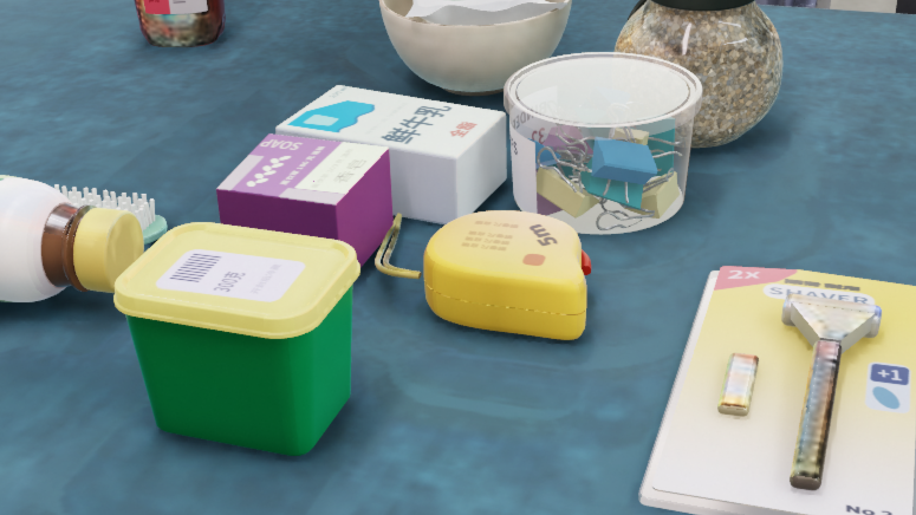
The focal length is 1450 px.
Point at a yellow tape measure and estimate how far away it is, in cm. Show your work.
Pixel: (507, 255)
Edge pixels: (424, 262), (586, 280)
Size in the image = √((586 - 424)² + (280 - 262)²) = 163 px
True size ≈ 7.5 cm
Distance = focal length · true size / size in the image = 1450 · 7.5 / 163 = 66.7 cm
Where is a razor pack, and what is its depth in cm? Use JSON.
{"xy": [774, 432], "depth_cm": 57.3}
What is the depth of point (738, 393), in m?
0.588
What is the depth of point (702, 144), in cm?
81.1
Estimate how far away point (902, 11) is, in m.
1.082
